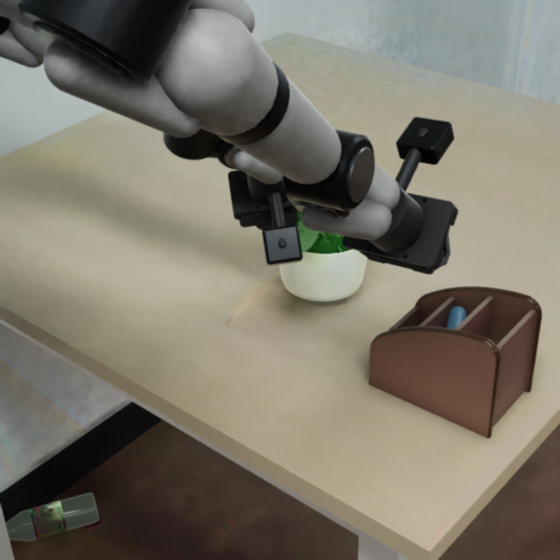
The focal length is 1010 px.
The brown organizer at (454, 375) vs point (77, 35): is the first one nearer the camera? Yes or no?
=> No
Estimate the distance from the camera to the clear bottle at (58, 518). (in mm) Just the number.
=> 1969
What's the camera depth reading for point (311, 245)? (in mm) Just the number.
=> 1210
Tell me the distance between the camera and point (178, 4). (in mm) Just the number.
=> 592
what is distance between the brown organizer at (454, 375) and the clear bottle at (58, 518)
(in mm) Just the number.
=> 1144
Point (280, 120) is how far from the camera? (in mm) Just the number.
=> 689
